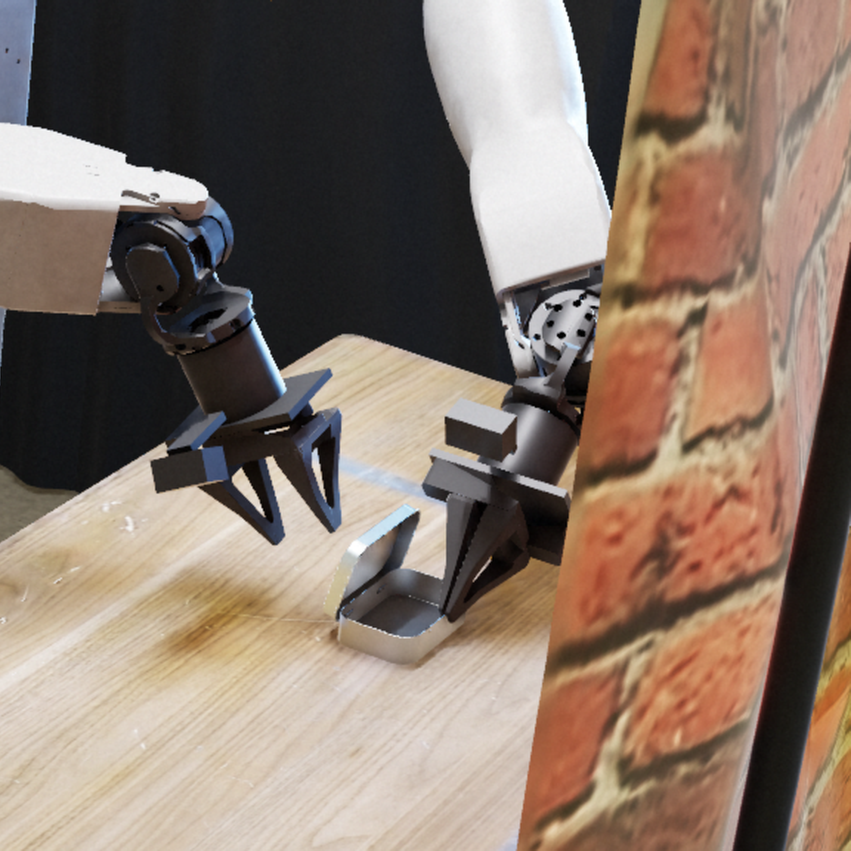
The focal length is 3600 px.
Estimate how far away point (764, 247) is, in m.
1.263
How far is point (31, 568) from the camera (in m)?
2.454
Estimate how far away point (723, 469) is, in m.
1.247
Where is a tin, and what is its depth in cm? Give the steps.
Location: (374, 612)
Edge pixels: (361, 534), (415, 661)
Span in the image = √((415 - 361)² + (661 - 534)²) = 138 px
Real span ≈ 9.1 cm
Depth = focal length × real span / span in the image = 3600 × 9.1 / 138 = 237.4 cm
